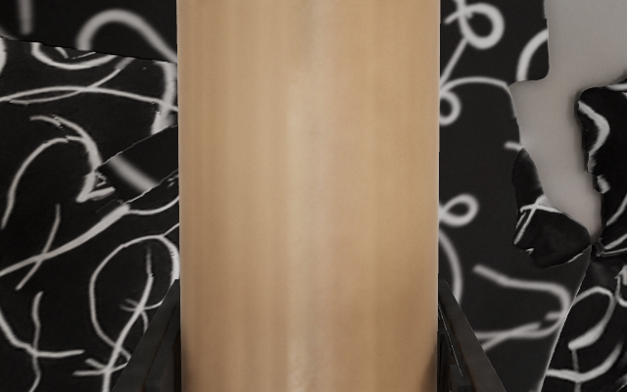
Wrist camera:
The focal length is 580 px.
Which is farther out, the spot at (390, 344) or the spot at (79, 93)?
Answer:
the spot at (79, 93)
Work out how far the spot at (306, 186) is from the camera's viewpoint.
Answer:
12.7 cm
The spot at (390, 344) is how far from the spot at (79, 93)?
Answer:
21.4 cm
Estimate how far from the lens the spot at (447, 341) is.
Answer:
14.8 cm
The spot at (306, 186) to the spot at (564, 269), how far?
Answer:
27.5 cm
Give an estimate of the distance between the spot at (255, 120) and the spot at (447, 341).
Answer:
7.4 cm
In this picture, how far from the camera is the spot at (564, 269)?
Answer:
35.1 cm
What's the distance from my viewpoint to the spot at (482, 240)?
Answer:
35.2 cm
